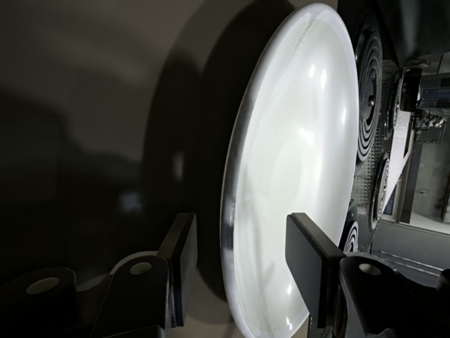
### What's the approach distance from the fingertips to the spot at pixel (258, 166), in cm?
3.6 cm

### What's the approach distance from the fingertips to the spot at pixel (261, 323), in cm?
1.5 cm

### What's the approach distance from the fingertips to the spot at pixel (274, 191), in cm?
5.8 cm

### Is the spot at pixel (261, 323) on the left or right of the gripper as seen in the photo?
right

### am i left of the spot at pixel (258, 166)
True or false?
true

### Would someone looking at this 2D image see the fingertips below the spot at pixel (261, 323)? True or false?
false

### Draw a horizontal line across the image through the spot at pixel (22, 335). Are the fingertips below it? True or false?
false

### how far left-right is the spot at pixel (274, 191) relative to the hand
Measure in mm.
26 mm right

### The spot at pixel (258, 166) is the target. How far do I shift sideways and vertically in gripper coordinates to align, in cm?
1.1 cm right and 2.3 cm up

